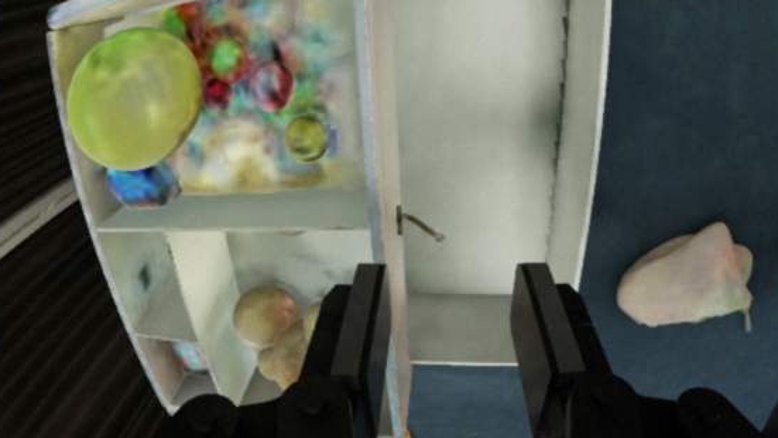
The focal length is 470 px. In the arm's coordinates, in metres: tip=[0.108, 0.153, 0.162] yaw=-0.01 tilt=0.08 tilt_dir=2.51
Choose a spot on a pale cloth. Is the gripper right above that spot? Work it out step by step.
Pale cloth: at (705, 267)
Where the gripper would land: (460, 127)
Gap right in the image ≈ 0.242 m
Gap up in the image ≈ -0.158 m
Image right, in the arm's axes = (cos(yaw), sin(yaw)) = (cos(-0.01), sin(-0.01)) = (1.000, -0.010)
Image up, in the arm's axes = (-sin(yaw), cos(yaw)) = (0.010, 1.000)
Move = gap right × image right + gap up × image up = 0.242 × (1.000, -0.010) + (-0.158) × (0.010, 1.000) = (0.240, -0.160) m
Target = tip + move = (0.108, 0.153) + (0.240, -0.160) = (0.348, -0.007) m
Distance to move = √(0.240² + (-0.160)²) = 0.288 m
Lined up (within 0.02 m)? 0.288 ≥ 0.02, so no
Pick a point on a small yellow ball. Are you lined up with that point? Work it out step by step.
Small yellow ball: at (302, 147)
Where the gripper would land: (460, 127)
Gap right in the image ≈ -0.051 m
Gap up in the image ≈ 0.020 m, ignoring height (the point only appears below the landing spot because of the viewpoint)
Image right, in the arm's axes = (cos(yaw), sin(yaw)) = (cos(-0.01), sin(-0.01)) = (1.000, -0.010)
Image up, in the arm's axes = (-sin(yaw), cos(yaw)) = (0.010, 1.000)
Move = gap right × image right + gap up × image up = -0.051 × (1.000, -0.010) + 0.020 × (0.010, 1.000) = (-0.051, 0.021) m
Target = tip + move = (0.108, 0.153) + (-0.051, 0.021) = (0.057, 0.174) m
Distance to move = √((-0.051)² + 0.021²) = 0.055 m
Lined up (within 0.02 m)? 0.055 ≥ 0.02, so no
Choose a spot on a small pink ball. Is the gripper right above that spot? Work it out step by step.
Small pink ball: at (273, 91)
Where the gripper would land: (460, 127)
Gap right in the image ≈ -0.060 m
Gap up in the image ≈ 0.040 m
Image right, in the arm's axes = (cos(yaw), sin(yaw)) = (cos(-0.01), sin(-0.01)) = (1.000, -0.010)
Image up, in the arm's axes = (-sin(yaw), cos(yaw)) = (0.010, 1.000)
Move = gap right × image right + gap up × image up = -0.060 × (1.000, -0.010) + 0.040 × (0.010, 1.000) = (-0.060, 0.041) m
Target = tip + move = (0.108, 0.153) + (-0.060, 0.041) = (0.048, 0.194) m
Distance to move = √((-0.060)² + 0.041²) = 0.073 m
Lined up (within 0.02 m)? 0.073 ≥ 0.02, so no
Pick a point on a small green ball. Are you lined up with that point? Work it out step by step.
Small green ball: at (222, 64)
Where the gripper would land: (460, 127)
Gap right in the image ≈ -0.079 m
Gap up in the image ≈ 0.050 m
Image right, in the arm's axes = (cos(yaw), sin(yaw)) = (cos(-0.01), sin(-0.01)) = (1.000, -0.010)
Image up, in the arm's axes = (-sin(yaw), cos(yaw)) = (0.010, 1.000)
Move = gap right × image right + gap up × image up = -0.079 × (1.000, -0.010) + 0.050 × (0.010, 1.000) = (-0.079, 0.051) m
Target = tip + move = (0.108, 0.153) + (-0.079, 0.051) = (0.029, 0.204) m
Distance to move = √((-0.079)² + 0.051²) = 0.094 m
Lined up (within 0.02 m)? 0.094 ≥ 0.02, so no
